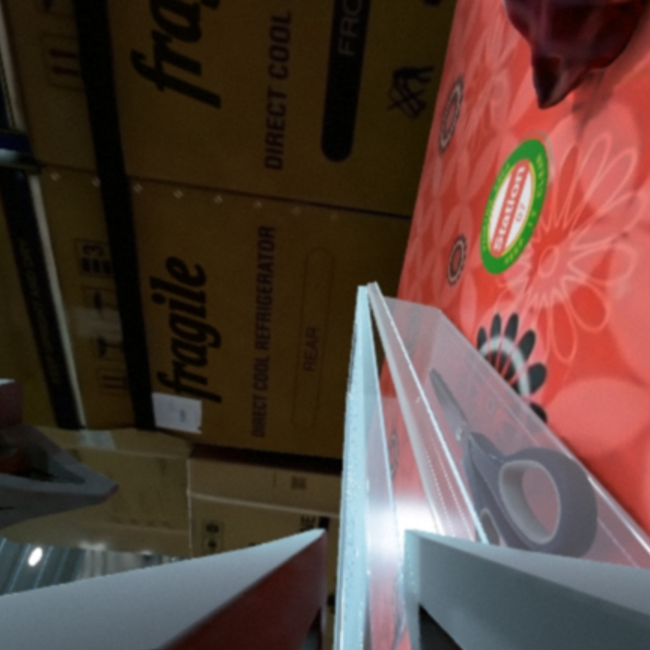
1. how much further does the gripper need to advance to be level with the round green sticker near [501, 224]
6.0 inches
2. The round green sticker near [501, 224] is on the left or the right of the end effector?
right
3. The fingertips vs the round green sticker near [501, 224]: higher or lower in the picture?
lower
